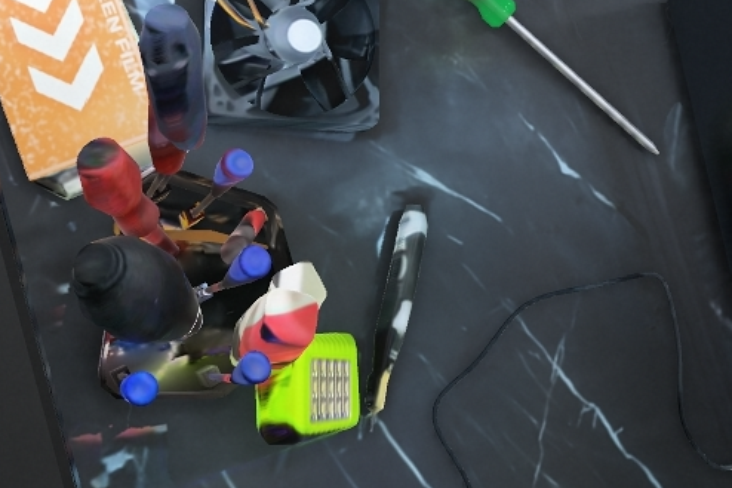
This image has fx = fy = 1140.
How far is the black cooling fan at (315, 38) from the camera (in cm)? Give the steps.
Physical size ~ 12.8 cm
Opposite edges: (201, 34), (379, 41)
Apparent size = sqrt((379 - 201)**2 + (41 - 34)**2) = 178 px
Depth = focal length * physical size / apparent size = 1140 * 12.8 / 178 = 82.0 cm
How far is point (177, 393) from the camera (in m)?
0.721
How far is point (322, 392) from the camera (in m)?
0.709
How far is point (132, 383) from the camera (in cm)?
59.1
